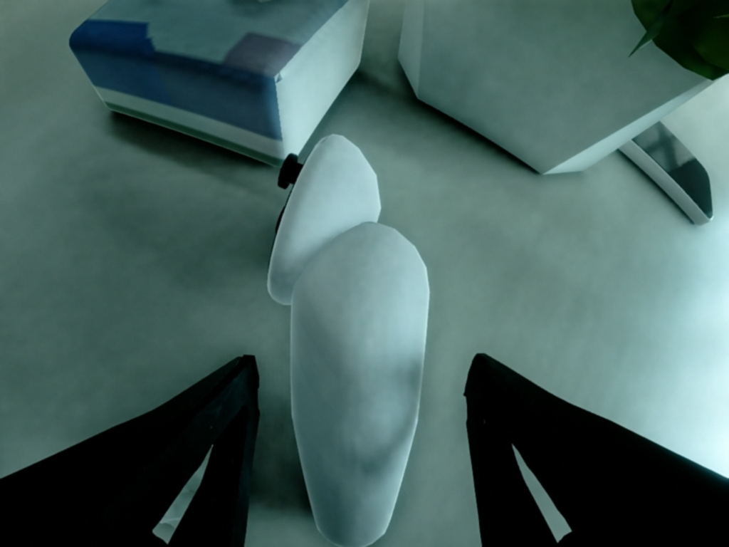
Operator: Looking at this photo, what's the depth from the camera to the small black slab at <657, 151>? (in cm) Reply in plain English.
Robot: From the viewpoint of this photo, the small black slab at <657, 151> is 17.6cm away.
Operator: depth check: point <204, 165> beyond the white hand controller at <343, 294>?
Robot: yes
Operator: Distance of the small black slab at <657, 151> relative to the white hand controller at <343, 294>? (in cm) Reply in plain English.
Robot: The white hand controller at <343, 294> and the small black slab at <657, 151> are 24.8cm apart.
